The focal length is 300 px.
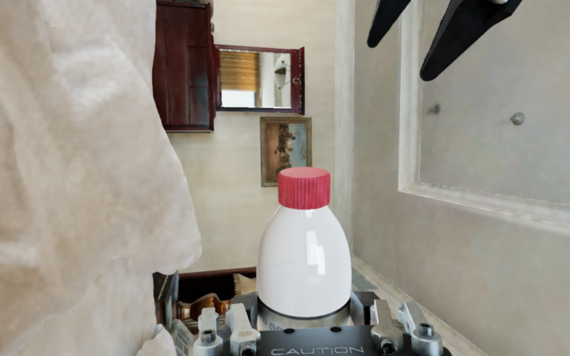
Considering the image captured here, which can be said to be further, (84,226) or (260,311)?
(84,226)

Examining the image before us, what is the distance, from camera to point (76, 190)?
14.24 inches

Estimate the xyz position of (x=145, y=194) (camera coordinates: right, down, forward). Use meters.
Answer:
(-0.259, 0.030, 0.565)

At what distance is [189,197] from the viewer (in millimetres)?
849

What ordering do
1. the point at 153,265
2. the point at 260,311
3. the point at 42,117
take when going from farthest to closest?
the point at 153,265
the point at 42,117
the point at 260,311

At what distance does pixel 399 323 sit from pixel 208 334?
9.5 centimetres

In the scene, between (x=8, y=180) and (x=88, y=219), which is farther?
(x=88, y=219)

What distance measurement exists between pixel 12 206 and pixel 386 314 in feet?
0.842

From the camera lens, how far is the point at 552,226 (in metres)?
1.523

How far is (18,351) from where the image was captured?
0.484m

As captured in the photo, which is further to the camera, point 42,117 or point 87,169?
point 87,169

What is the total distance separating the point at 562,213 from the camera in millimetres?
1583

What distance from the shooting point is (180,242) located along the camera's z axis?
110.3cm

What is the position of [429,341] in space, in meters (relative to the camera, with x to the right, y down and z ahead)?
(0.049, 0.055, 0.103)

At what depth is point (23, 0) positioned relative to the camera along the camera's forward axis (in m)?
0.243

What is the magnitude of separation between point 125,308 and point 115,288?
0.125 metres

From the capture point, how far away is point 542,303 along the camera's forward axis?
158.2 cm

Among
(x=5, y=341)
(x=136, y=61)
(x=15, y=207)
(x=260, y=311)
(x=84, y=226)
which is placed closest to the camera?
(x=260, y=311)

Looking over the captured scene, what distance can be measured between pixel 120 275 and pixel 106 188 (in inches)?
31.46

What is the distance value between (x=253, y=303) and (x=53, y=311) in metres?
0.318

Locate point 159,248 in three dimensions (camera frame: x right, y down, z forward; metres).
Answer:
(-0.469, 0.264, 1.131)

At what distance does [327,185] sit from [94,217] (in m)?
0.377

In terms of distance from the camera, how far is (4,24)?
9.29 inches
